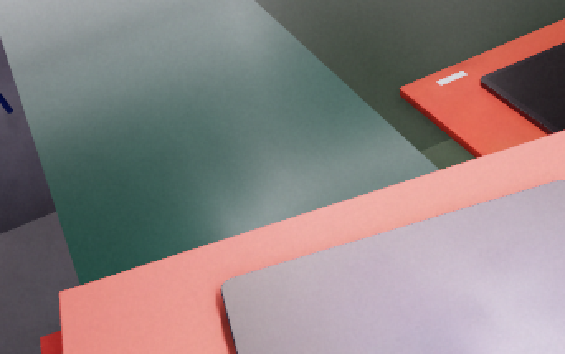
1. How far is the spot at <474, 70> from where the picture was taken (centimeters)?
102.4 cm
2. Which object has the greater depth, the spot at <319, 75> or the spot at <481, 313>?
The spot at <319, 75>
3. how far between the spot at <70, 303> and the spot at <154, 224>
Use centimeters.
37.8 cm
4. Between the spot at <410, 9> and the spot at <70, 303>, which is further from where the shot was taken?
The spot at <410, 9>
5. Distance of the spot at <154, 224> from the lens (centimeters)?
90.7 cm
